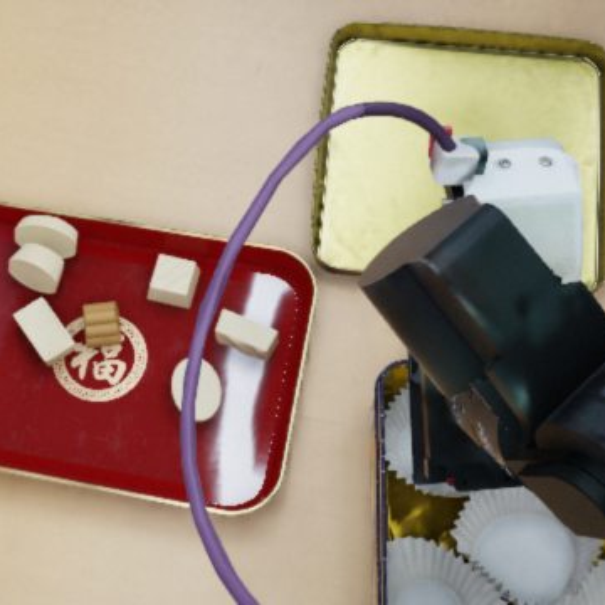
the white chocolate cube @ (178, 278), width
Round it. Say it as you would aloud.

Three centimetres

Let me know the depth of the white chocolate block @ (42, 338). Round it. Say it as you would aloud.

Eighty-nine centimetres

